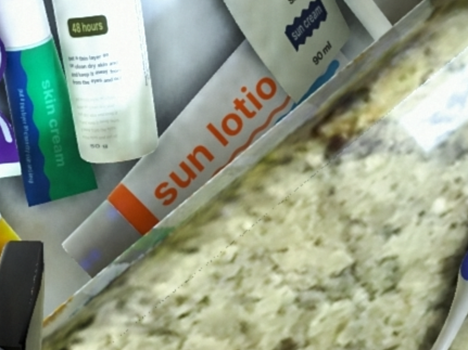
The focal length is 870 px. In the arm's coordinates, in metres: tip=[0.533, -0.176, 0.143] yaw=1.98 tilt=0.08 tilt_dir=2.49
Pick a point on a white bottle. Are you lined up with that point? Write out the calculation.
White bottle: pixel (100, 43)
Spot straight below the gripper: (151, 55)
Gap right in the picture ~ -0.026 m
Gap up in the picture ~ 0.010 m
Picture right, in the arm's axes = (cos(yaw), sin(yaw)) = (cos(1.98), sin(1.98)) = (-0.398, 0.917)
Picture up, in the arm's axes = (-sin(yaw), cos(yaw)) = (-0.917, -0.398)
Move = gap right * picture right + gap up * picture up = -0.026 * (-0.398, 0.917) + 0.010 * (-0.917, -0.398) = (0.001, -0.028) m
New position = tip + move = (0.533, -0.176) + (0.001, -0.028) = (0.534, -0.204) m
Length of the move = sqrt(0.001**2 + (-0.028)**2) = 0.028 m
Lined up (within 0.02 m)? 0.028 >= 0.02, so no
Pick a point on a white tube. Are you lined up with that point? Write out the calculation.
White tube: pixel (294, 42)
Spot straight below the gripper: (151, 55)
Gap right in the picture ~ 0.061 m
Gap up in the picture ~ 0.013 m
Picture right, in the arm's axes = (cos(yaw), sin(yaw)) = (cos(1.98), sin(1.98)) = (-0.398, 0.917)
Picture up, in the arm's axes = (-sin(yaw), cos(yaw)) = (-0.917, -0.398)
Move = gap right * picture right + gap up * picture up = 0.061 * (-0.398, 0.917) + 0.013 * (-0.917, -0.398) = (-0.036, 0.051) m
New position = tip + move = (0.533, -0.176) + (-0.036, 0.051) = (0.497, -0.125) m
Length of the move = sqrt((-0.036)**2 + 0.051**2) = 0.062 m
Lined up (within 0.02 m)? 0.062 >= 0.02, so no
